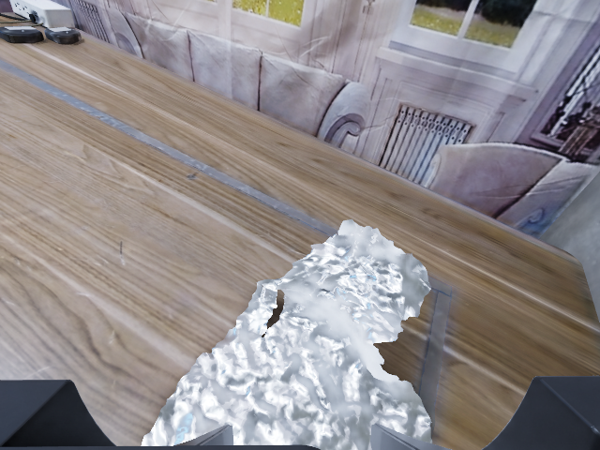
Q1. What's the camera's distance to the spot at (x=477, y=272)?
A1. ~47.0 centimeters

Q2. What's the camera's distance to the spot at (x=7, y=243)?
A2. ~34.0 centimeters

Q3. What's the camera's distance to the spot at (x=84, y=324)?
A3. ~29.5 centimeters

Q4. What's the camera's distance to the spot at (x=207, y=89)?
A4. ~73.7 centimeters

